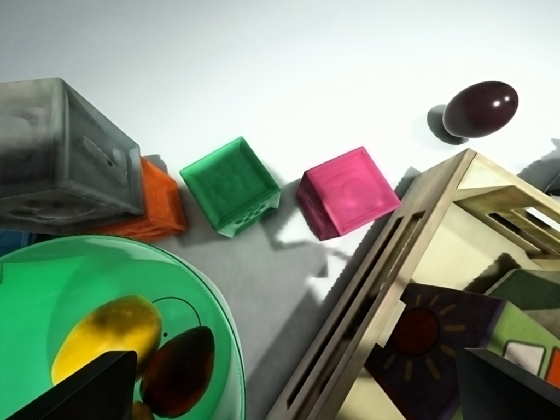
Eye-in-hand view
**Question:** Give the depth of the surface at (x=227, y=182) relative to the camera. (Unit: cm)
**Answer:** 13.1 centimetres

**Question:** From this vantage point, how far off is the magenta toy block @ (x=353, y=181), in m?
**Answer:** 0.133 metres

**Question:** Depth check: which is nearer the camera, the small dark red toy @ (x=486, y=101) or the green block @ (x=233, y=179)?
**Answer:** the green block

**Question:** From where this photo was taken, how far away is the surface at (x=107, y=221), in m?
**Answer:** 0.114 metres

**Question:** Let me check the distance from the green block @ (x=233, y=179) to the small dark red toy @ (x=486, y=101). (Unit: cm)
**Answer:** 23.9 centimetres

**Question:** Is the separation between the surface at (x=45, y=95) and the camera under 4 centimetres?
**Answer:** no

